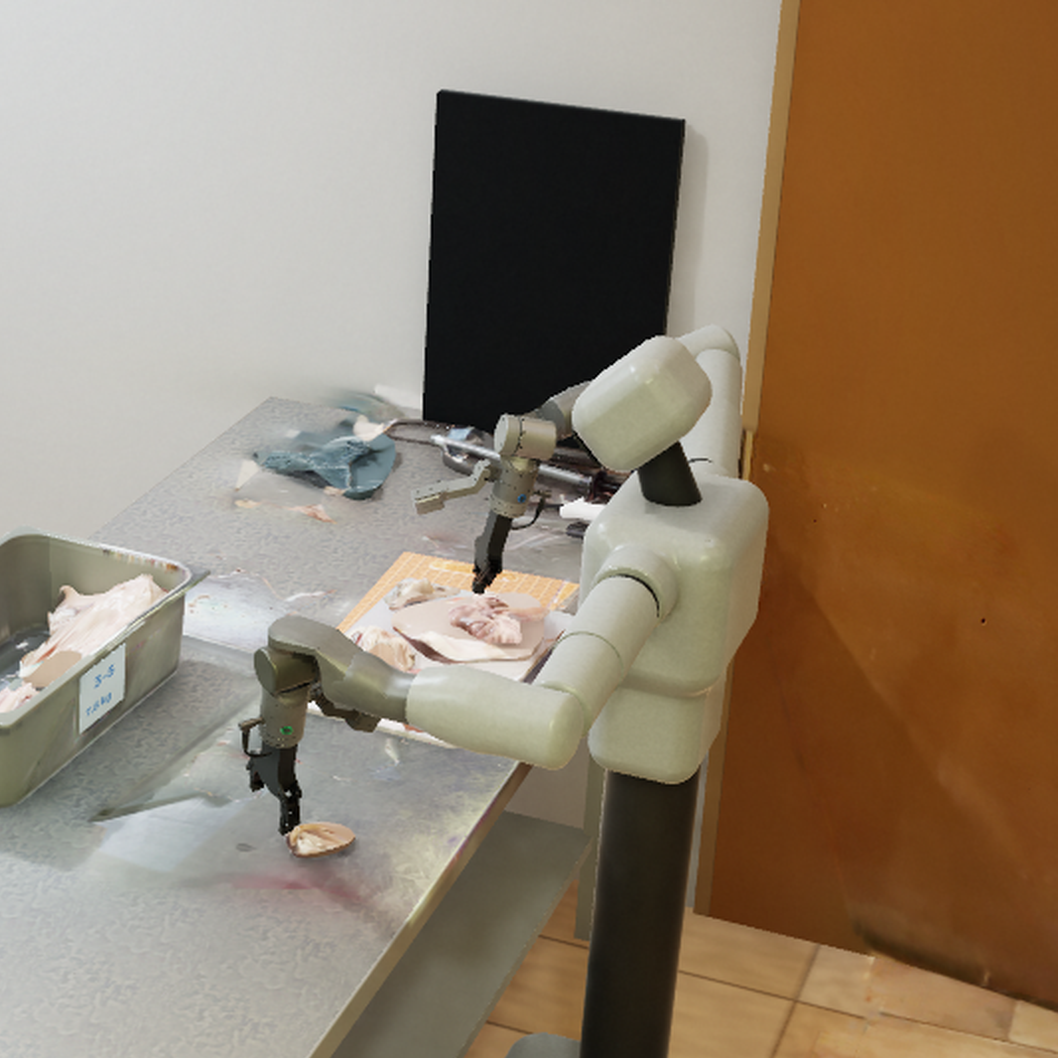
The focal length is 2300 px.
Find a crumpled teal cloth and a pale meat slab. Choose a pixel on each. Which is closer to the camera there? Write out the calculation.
Crumpled teal cloth: pixel (368, 471), depth: about 404.4 cm
Pale meat slab: pixel (433, 624), depth: about 345.5 cm
Depths: 345.5 < 404.4
Answer: pale meat slab
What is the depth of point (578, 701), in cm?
259.2
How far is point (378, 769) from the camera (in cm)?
312.8
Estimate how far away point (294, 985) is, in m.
2.676
